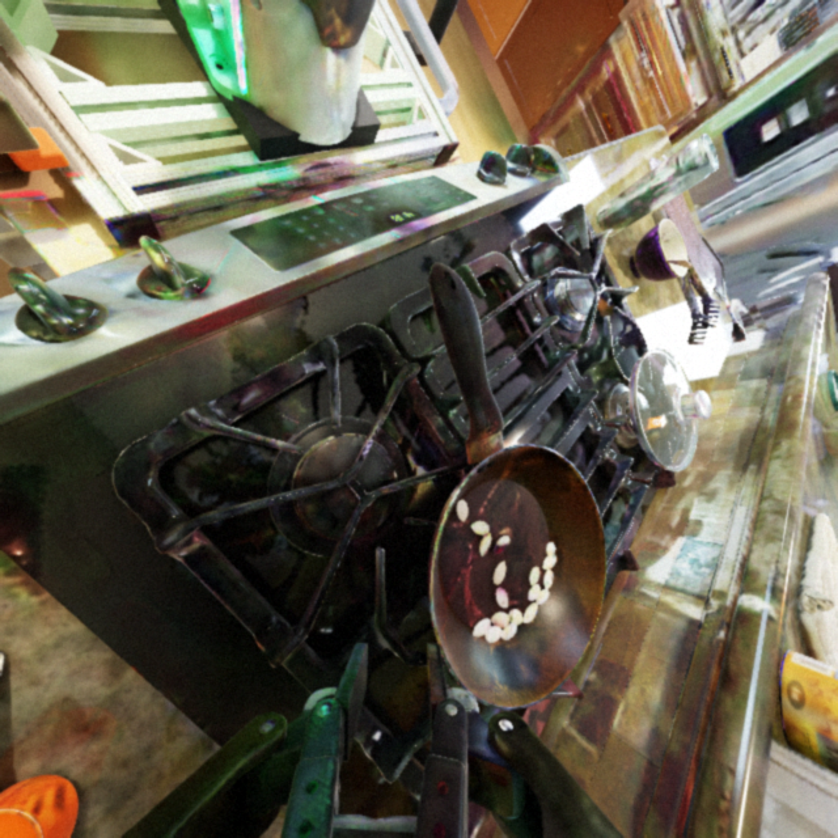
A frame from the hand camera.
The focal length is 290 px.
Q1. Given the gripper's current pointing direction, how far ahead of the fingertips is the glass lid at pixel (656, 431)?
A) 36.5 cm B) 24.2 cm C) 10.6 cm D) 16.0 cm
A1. B)

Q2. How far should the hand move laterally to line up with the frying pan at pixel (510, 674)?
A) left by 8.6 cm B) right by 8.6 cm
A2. B)

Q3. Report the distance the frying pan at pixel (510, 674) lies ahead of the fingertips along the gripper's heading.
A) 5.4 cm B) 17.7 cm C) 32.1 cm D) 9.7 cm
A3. D)

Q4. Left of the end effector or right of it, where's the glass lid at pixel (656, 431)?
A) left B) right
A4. B)

